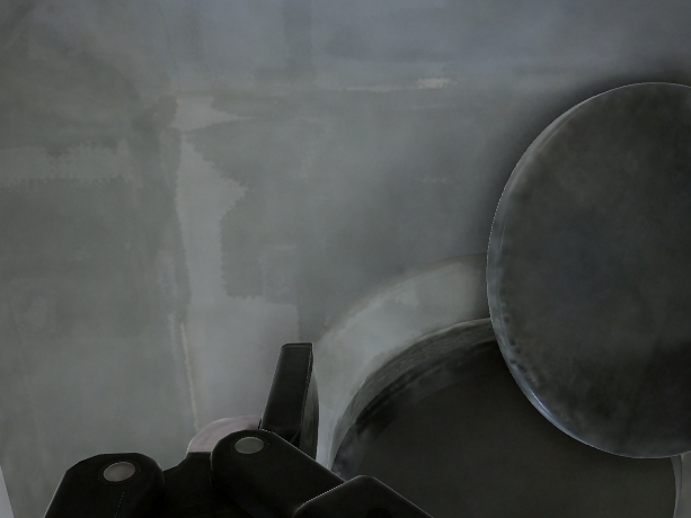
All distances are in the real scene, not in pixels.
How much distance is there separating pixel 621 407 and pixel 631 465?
0.060ft

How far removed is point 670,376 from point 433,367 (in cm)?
5.0

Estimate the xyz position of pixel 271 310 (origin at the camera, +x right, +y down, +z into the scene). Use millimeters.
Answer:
(-18, 12, 173)

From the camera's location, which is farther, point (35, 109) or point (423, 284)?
point (423, 284)

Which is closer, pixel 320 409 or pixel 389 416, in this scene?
pixel 389 416

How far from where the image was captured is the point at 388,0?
0.455 feet

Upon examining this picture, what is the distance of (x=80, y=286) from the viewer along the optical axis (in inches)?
6.23

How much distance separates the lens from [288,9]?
140mm

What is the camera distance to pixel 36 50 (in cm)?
13.8

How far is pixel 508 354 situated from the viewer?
141mm

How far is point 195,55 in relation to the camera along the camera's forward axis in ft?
0.49

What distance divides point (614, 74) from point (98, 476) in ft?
0.42

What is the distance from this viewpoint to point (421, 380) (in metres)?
0.15

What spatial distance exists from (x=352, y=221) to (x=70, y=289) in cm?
6.3

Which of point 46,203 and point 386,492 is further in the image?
point 46,203

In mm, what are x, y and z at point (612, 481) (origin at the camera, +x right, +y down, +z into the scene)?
(59, 49, 156)

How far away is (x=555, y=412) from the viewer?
14.2 cm
